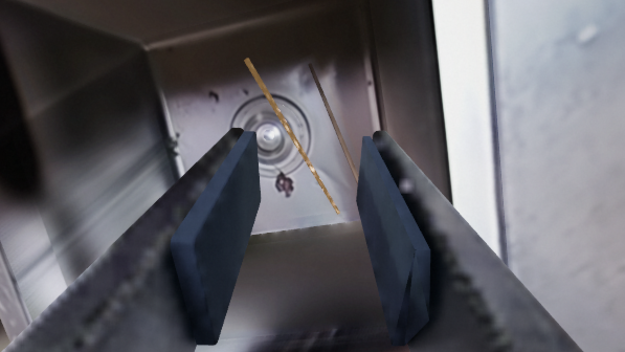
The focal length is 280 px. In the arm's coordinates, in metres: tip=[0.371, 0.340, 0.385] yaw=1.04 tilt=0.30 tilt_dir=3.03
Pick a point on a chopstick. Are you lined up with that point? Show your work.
Chopstick: at (342, 141)
Going straight down, the gripper lands at: (338, 126)
Offset right in the picture ≈ 0.007 m
Offset up in the picture ≈ -0.019 m
Picture right, in the arm's axes = (cos(yaw), sin(yaw)) = (cos(1.04), sin(1.04)) = (0.506, 0.862)
Picture up, in the arm's axes = (-sin(yaw), cos(yaw)) = (-0.862, 0.506)
Move = offset right · picture right + offset up · picture up = 0.007 · (0.506, 0.862) + (-0.019) · (-0.862, 0.506) = (0.020, -0.004) m
Goal = tip + move = (0.371, 0.340) + (0.020, -0.004) = (0.391, 0.336) m
Distance to move = √(0.020² + (-0.004)²) = 0.02040 m
Lined up (within 0.02 m)? 0.02040 ≥ 0.02, so no
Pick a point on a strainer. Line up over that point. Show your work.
Strainer: at (270, 147)
Going straight down, the gripper lands at: (338, 126)
Offset right in the picture ≈ -0.089 m
Offset up in the picture ≈ -0.030 m
Picture right, in the arm's axes = (cos(yaw), sin(yaw)) = (cos(1.04), sin(1.04)) = (0.506, 0.862)
Picture up, in the arm's axes = (-sin(yaw), cos(yaw)) = (-0.862, 0.506)
Move = offset right · picture right + offset up · picture up = -0.089 · (0.506, 0.862) + (-0.030) · (-0.862, 0.506) = (-0.019, -0.092) m
Goal = tip + move = (0.371, 0.340) + (-0.019, -0.092) = (0.352, 0.248) m
Distance to move = √((-0.019)² + (-0.092)²) = 0.094 m
Lined up to begin with (within 0.02 m)? 0.094 ≥ 0.02, so no
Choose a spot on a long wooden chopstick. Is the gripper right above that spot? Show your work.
Long wooden chopstick: at (328, 196)
Going straight down, the gripper lands at: (338, 126)
Offset right in the picture ≈ -0.009 m
Offset up in the picture ≈ -0.093 m
Picture right, in the arm's axes = (cos(yaw), sin(yaw)) = (cos(1.04), sin(1.04)) = (0.506, 0.862)
Picture up, in the arm's axes = (-sin(yaw), cos(yaw)) = (-0.862, 0.506)
Move = offset right · picture right + offset up · picture up = -0.009 · (0.506, 0.862) + (-0.093) · (-0.862, 0.506) = (0.076, -0.055) m
Goal = tip + move = (0.371, 0.340) + (0.076, -0.055) = (0.447, 0.285) m
Distance to move = √(0.076² + (-0.055)²) = 0.094 m
Lined up (within 0.02 m)? 0.094 ≥ 0.02, so no
